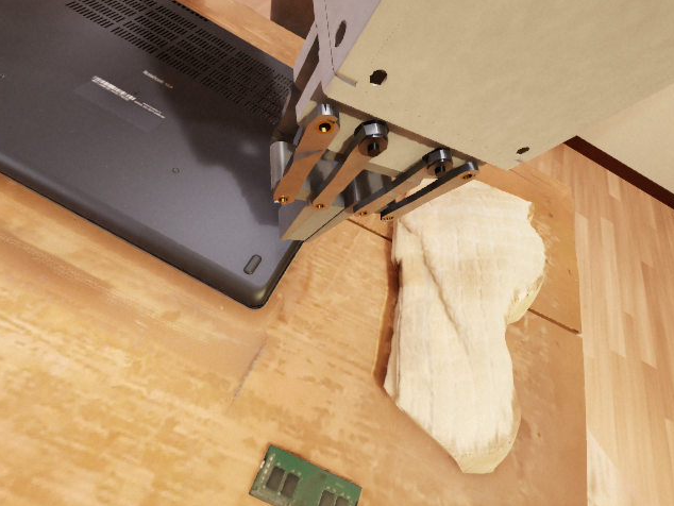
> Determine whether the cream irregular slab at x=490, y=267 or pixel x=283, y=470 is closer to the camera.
Weighing the cream irregular slab at x=490, y=267 against pixel x=283, y=470 for camera distance, the nearer is pixel x=283, y=470.
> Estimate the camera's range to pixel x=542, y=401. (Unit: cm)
Seen from the camera, pixel x=542, y=401 lies at a depth of 26 centimetres.
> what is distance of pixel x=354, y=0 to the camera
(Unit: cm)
From the viewpoint of this photo, pixel x=354, y=0 is 6 centimetres away.
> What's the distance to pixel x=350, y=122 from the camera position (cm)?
From where the picture was taken, pixel x=350, y=122 is about 9 centimetres away.
